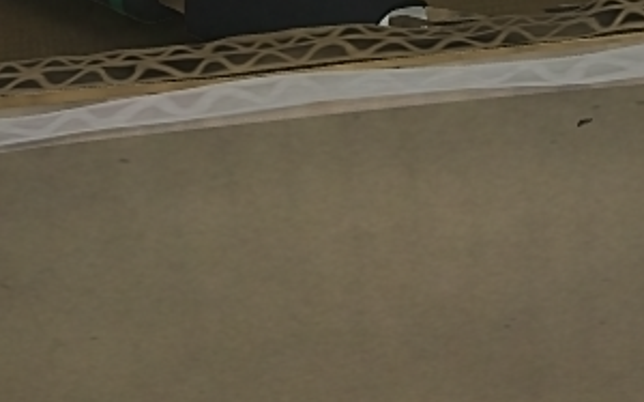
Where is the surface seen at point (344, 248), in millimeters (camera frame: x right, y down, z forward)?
(3, 6, 574)

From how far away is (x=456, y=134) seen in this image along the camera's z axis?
55.4 cm

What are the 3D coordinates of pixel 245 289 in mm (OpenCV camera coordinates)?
(-9, 11, 581)

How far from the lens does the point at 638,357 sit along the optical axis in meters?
0.606

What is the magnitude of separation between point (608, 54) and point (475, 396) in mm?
189

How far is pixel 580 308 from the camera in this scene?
593 millimetres

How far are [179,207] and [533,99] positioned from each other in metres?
0.046

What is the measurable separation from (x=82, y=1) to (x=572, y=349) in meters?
0.156

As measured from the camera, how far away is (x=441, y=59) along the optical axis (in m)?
0.542

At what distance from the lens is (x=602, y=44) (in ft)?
1.776

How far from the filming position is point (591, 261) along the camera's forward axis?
583mm

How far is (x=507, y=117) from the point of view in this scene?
1.810 ft

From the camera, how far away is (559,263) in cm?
58.2

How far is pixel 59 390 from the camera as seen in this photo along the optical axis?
23.60 inches

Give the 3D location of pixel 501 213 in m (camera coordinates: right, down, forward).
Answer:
(0.022, 0.002, 0.571)
